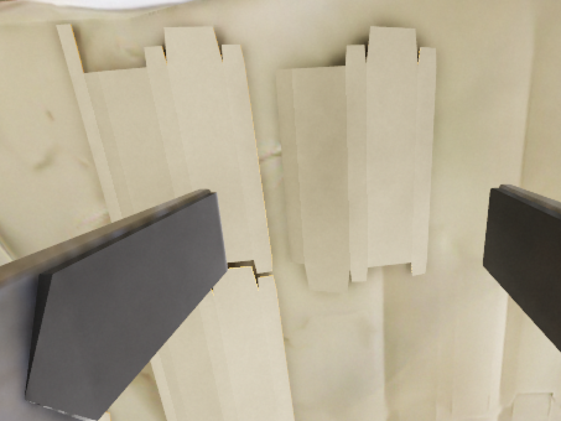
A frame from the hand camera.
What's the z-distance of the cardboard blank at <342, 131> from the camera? 13.3 cm
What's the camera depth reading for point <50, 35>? 17.2 cm
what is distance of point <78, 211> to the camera 20.0 cm
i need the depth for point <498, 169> 12.2 cm
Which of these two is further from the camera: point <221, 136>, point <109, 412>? point <109, 412>
